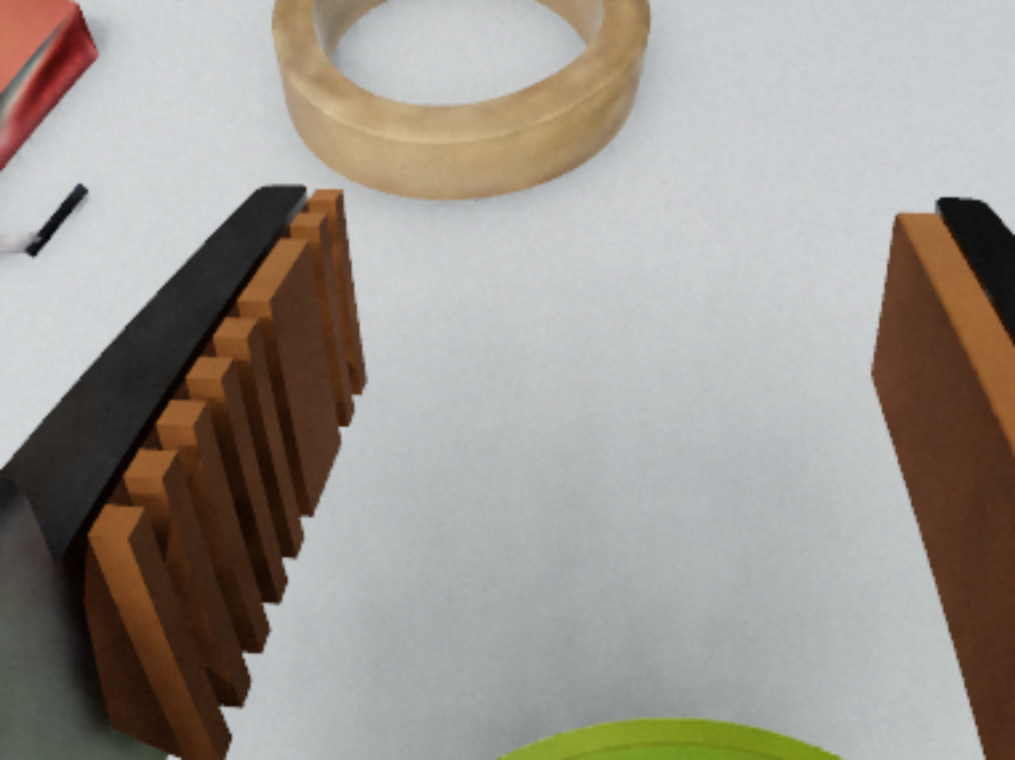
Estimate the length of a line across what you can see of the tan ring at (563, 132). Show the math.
Physical size ≈ 9.5 cm
Edge pixels: (274, 46), (646, 46)
Size in pixels = 646 - 274 = 372 px
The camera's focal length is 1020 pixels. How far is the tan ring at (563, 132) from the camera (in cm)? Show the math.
Distance = focal length * physical size / size in pixels = 1020 * 9.5 / 372 = 26.0 cm
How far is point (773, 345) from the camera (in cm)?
24.0
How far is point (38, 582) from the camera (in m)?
0.035
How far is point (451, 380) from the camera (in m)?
0.224
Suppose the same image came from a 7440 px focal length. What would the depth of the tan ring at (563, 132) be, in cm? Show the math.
Distance = focal length * physical size / size in pixels = 7440 * 9.5 / 372 = 190.0 cm
